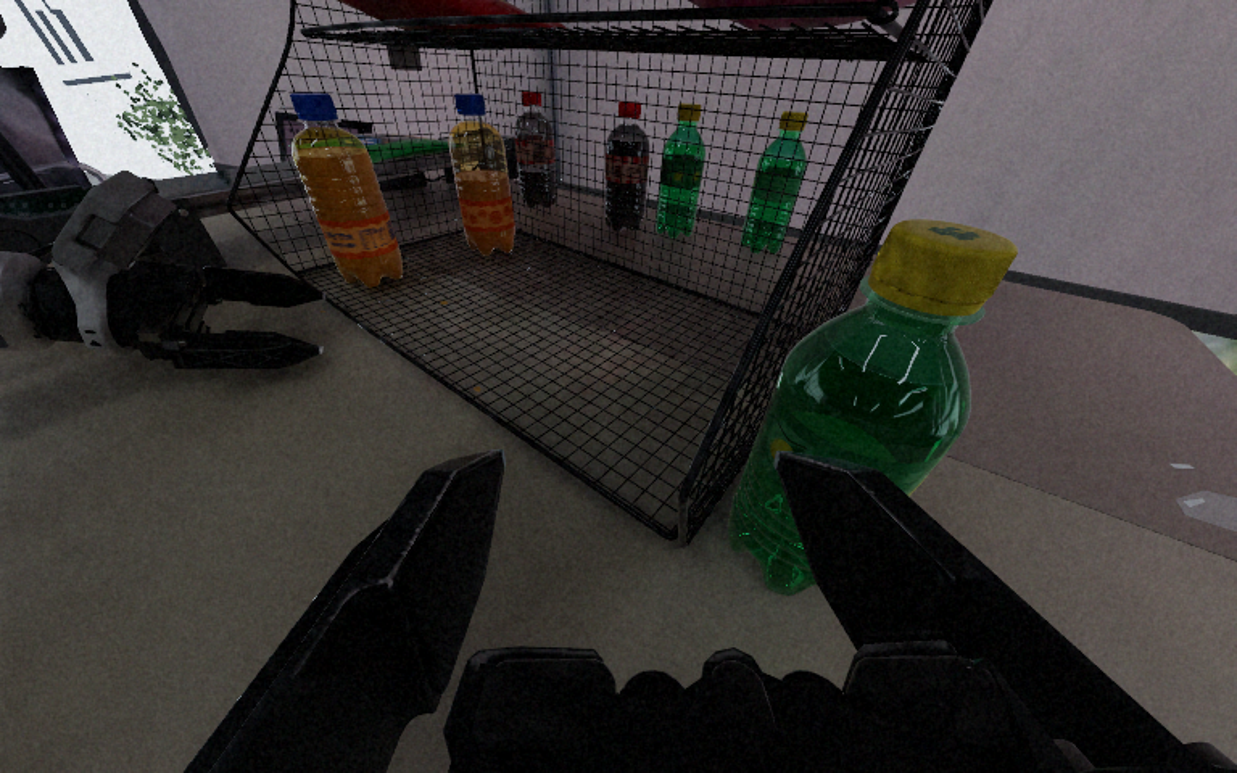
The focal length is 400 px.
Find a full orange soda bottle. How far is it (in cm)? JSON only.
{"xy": [335, 203], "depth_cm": 35.6}
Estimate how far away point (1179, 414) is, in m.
0.31
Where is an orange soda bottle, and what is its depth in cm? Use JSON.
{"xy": [472, 176], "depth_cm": 43.4}
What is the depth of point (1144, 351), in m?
0.38
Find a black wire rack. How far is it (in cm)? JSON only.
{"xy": [403, 58], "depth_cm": 43.0}
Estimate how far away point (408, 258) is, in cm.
47.6
